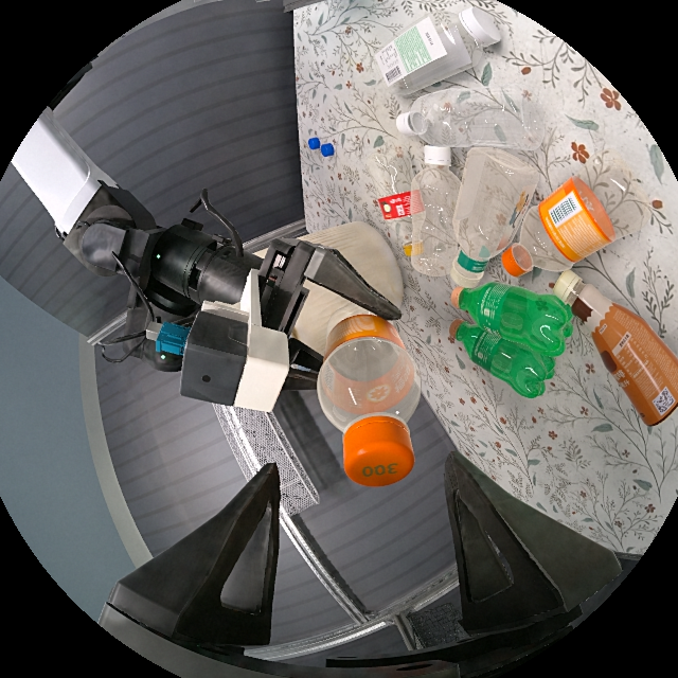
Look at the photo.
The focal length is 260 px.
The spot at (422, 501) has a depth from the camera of 55 cm.
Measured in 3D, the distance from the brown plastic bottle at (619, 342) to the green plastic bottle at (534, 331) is 9 cm.
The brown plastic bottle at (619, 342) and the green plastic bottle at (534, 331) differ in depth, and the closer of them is the brown plastic bottle.
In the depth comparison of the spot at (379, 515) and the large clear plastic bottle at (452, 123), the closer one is the large clear plastic bottle at (452, 123).
